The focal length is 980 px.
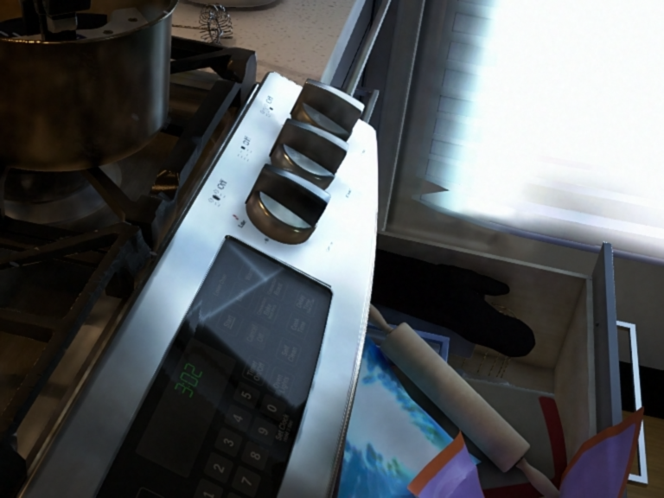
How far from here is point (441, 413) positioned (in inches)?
59.39

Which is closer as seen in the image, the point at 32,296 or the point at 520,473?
the point at 32,296

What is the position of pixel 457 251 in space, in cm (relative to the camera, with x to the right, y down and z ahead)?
(21.9, 0.4, 171.0)

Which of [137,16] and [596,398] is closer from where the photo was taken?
[137,16]

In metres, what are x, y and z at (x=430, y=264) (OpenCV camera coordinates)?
(0.169, 0.026, 1.694)

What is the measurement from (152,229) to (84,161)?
6.9 cm

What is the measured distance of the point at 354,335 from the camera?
0.655 metres

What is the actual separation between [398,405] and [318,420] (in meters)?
0.833

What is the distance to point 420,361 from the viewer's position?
1.480 meters

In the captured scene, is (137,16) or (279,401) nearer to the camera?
(279,401)

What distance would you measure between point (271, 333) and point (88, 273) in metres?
0.160

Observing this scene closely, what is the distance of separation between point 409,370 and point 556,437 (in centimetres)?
24.6

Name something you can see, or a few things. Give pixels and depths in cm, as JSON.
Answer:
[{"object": "black oven mitt", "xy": [430, 296], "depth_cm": 162.9}, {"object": "purple sheet", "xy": [601, 469], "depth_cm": 128.7}, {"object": "rolling pin", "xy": [417, 355], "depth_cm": 148.3}, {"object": "wire whisk", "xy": [221, 6], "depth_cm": 92.6}, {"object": "range knob", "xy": [273, 208], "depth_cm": 68.5}]

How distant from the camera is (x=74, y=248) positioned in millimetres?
608

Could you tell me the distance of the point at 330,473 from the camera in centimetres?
56.3

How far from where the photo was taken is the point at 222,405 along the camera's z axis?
566mm

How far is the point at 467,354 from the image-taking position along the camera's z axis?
1.664m

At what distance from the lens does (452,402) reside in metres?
1.463
